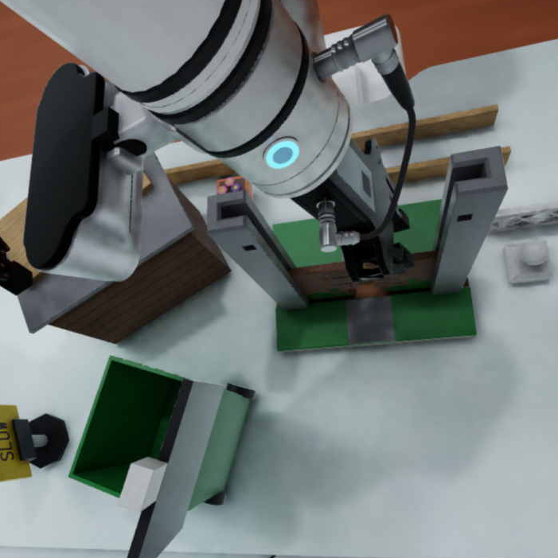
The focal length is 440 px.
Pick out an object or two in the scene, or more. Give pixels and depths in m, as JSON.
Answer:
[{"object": "slat", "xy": [485, 115], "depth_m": 0.458}, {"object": "sign stand", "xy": [40, 435], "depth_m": 0.482}, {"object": "trellis", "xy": [524, 217], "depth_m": 0.415}, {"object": "bin", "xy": [173, 449], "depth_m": 0.232}]

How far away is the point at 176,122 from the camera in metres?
0.16

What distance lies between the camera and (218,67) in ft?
0.46

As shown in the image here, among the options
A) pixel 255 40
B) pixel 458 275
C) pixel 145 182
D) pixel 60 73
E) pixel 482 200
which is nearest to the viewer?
pixel 255 40

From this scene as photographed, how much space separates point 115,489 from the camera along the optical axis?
1.116 feet

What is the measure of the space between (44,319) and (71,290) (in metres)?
0.04

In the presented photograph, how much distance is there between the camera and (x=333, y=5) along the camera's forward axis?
154.2cm

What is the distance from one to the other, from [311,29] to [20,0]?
708mm

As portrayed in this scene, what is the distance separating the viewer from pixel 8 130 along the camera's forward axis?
1.78 meters

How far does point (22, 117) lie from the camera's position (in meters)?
1.78

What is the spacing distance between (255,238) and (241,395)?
0.629ft

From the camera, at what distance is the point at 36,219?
195mm

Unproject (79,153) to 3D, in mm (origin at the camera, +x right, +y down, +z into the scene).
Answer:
(-81, -51, 187)

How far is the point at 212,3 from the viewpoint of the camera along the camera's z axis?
129 mm

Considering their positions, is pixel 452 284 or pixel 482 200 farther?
pixel 452 284

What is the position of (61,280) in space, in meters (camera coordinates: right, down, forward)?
(-0.196, 0.003, 0.402)

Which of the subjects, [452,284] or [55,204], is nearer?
[55,204]

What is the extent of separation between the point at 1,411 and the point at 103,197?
0.39 m
